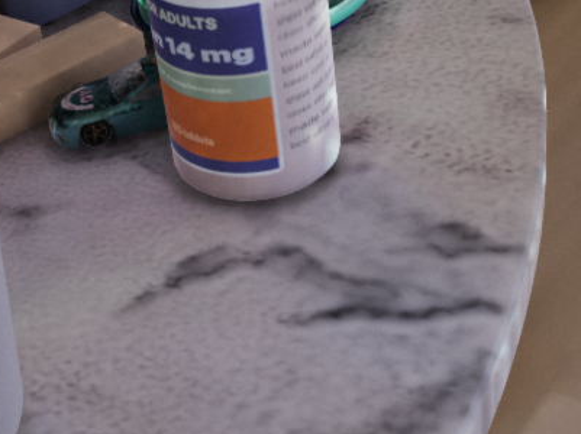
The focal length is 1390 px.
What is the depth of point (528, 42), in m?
0.470
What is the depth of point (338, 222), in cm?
40.6
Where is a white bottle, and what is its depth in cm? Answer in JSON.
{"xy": [244, 29], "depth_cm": 38.4}
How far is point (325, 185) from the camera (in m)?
0.422
